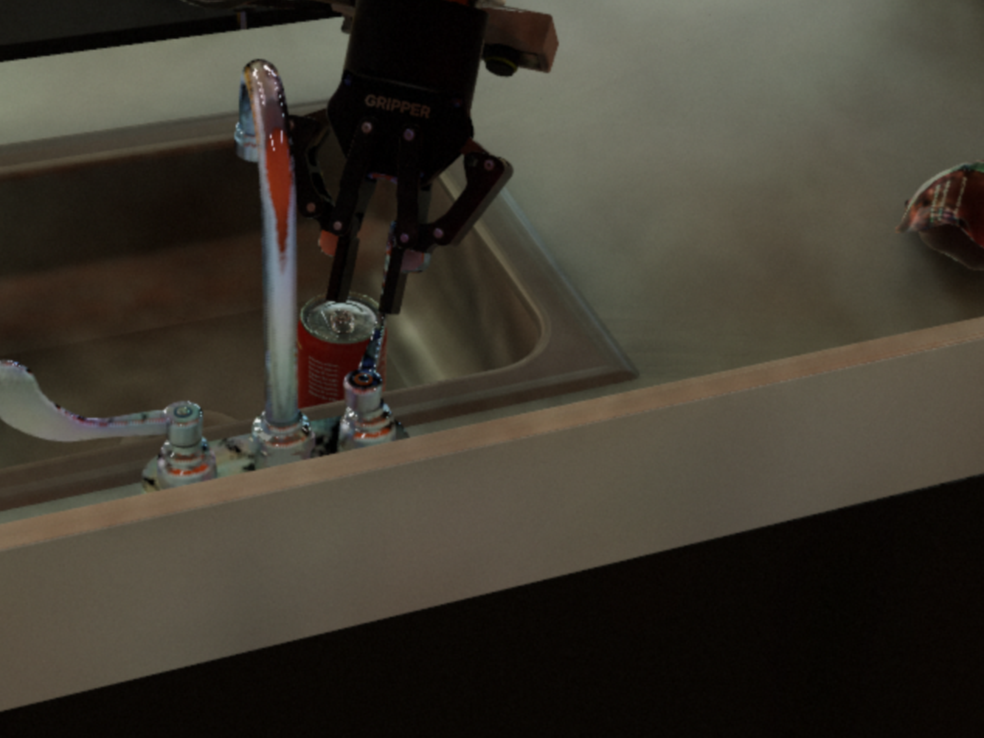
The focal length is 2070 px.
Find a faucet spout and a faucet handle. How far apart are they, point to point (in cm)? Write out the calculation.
Faucet spout: pixel (258, 126), depth ≈ 101.4 cm
Faucet handle: pixel (185, 418), depth ≈ 108.8 cm
Offset across the image ≈ 15.2 cm
Depth offset = 108.8 − 101.4 = 7.4 cm
Straight-line distance = √(offset across the image² + depth offset²) = √(15.2² + 7.4²) = 16.9 cm
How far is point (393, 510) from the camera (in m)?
1.036
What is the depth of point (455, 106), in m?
1.145
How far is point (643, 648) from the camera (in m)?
1.181
